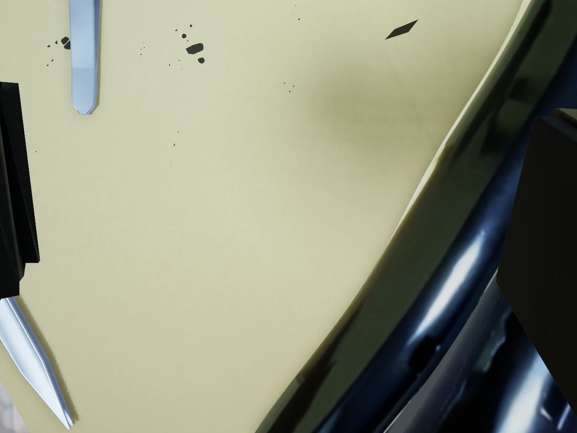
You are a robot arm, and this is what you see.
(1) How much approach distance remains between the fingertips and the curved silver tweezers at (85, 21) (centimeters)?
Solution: 17.7 centimeters
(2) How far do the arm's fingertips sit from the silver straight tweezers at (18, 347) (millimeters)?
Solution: 199 millimeters
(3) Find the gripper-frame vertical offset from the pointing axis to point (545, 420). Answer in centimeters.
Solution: 12.7 centimeters down
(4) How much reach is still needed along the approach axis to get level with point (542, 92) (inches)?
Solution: 6.1 inches
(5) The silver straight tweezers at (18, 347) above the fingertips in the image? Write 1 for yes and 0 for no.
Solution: 0
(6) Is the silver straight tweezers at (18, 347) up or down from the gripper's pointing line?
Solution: down
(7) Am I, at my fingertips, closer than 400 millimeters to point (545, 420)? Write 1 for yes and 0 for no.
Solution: 1
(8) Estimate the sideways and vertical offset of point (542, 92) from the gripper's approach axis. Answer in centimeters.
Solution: 10.4 centimeters right, 2.0 centimeters down
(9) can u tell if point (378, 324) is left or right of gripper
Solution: right
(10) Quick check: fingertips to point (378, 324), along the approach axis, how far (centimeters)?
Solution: 11.5 centimeters
